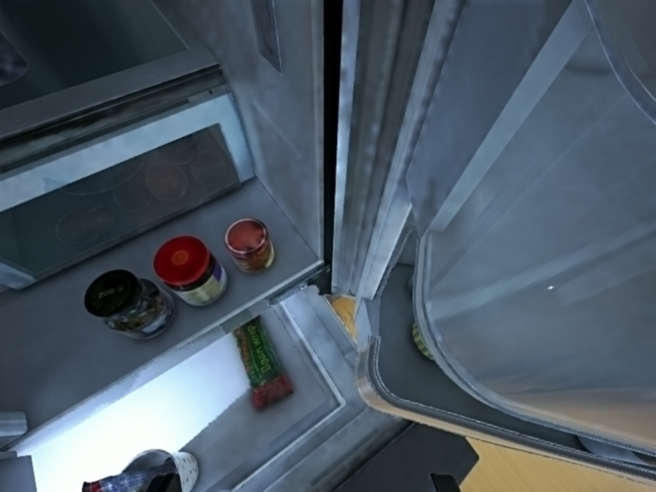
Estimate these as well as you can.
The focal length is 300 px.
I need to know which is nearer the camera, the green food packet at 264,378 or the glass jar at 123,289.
Pretty sure it's the glass jar.
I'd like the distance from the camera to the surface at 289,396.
Roughly 0.554 m from the viewpoint.
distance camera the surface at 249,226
I'd say 0.423 m.
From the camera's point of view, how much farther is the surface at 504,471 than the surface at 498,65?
I'd say 0.979 m.
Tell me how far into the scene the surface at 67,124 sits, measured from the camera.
Roughly 0.331 m.
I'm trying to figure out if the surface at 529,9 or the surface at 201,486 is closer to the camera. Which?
Should be the surface at 529,9.
